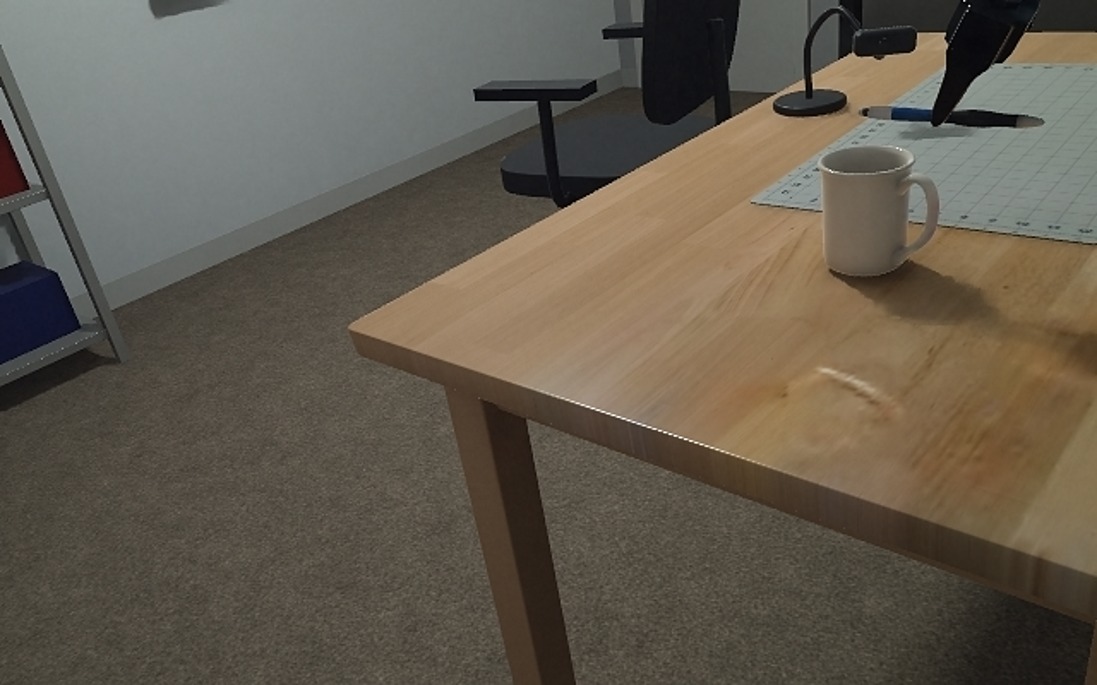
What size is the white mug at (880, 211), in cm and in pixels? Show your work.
Real size ≈ 11.4 cm
Endpoints: (876, 145), (884, 273)
Apparent size = sqrt((884 - 876)^2 + (273 - 145)^2) = 128 px
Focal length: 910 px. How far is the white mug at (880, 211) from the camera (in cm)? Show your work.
Distance from the camera = focal length * real size / apparent size = 910 * 11.4 / 128 = 81.0 cm
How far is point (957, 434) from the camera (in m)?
0.58
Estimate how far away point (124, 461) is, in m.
2.15
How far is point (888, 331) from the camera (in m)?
0.70
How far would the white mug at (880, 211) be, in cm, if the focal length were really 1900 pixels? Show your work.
Distance from the camera = focal length * real size / apparent size = 1900 * 11.4 / 128 = 169.2 cm
